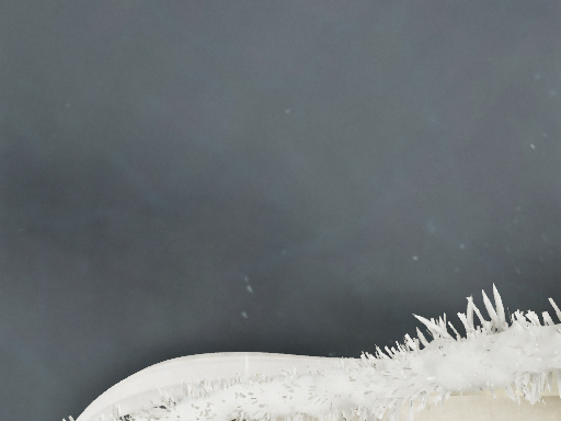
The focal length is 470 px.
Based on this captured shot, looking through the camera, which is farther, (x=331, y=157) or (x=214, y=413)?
(x=331, y=157)

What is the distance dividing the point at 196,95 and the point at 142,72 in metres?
0.021

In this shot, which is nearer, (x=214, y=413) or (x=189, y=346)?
(x=214, y=413)

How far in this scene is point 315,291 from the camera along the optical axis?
0.154 m

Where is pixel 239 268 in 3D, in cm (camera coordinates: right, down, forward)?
(-1.4, 1.9, 15.4)

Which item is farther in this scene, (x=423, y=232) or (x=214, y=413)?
(x=423, y=232)

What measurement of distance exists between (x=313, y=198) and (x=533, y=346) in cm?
10.3

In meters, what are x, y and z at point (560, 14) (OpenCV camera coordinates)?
(0.107, -0.075, 0.180)

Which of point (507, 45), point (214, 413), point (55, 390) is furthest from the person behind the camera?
point (507, 45)

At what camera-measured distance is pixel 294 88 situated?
0.169 metres

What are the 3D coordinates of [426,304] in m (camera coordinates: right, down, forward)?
(0.048, 0.031, 0.155)

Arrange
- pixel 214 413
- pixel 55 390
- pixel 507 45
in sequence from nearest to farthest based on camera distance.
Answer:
1. pixel 214 413
2. pixel 55 390
3. pixel 507 45

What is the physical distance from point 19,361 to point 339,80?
0.462 ft

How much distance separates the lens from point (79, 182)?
0.519 ft

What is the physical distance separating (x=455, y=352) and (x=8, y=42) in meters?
0.177

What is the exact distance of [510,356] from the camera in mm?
63

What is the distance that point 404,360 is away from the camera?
0.074 m

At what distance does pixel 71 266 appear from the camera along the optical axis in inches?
5.99

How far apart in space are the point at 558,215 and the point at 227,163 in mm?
116

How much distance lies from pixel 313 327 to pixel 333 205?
4.1 cm

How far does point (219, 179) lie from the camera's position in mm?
160

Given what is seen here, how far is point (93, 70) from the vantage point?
0.547 ft

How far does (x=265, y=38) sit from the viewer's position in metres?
0.172
